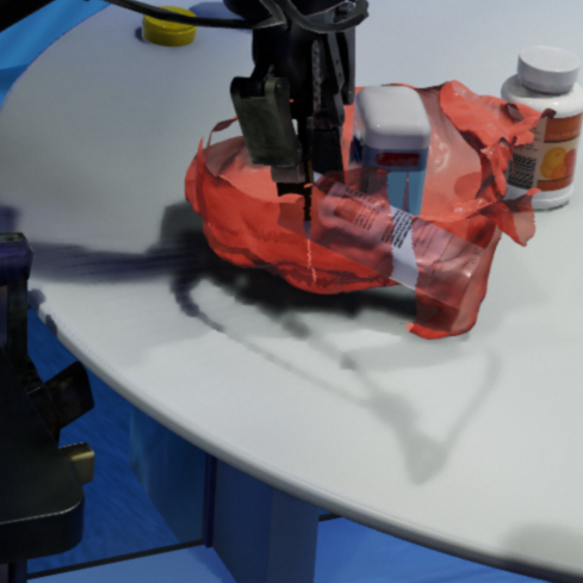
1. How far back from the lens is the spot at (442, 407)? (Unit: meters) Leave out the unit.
1.33
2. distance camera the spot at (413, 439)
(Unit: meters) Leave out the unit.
1.30
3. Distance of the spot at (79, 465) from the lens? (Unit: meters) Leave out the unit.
1.42
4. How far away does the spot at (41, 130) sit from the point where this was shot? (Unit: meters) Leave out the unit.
1.59
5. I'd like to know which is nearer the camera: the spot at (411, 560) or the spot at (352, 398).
spot at (352, 398)
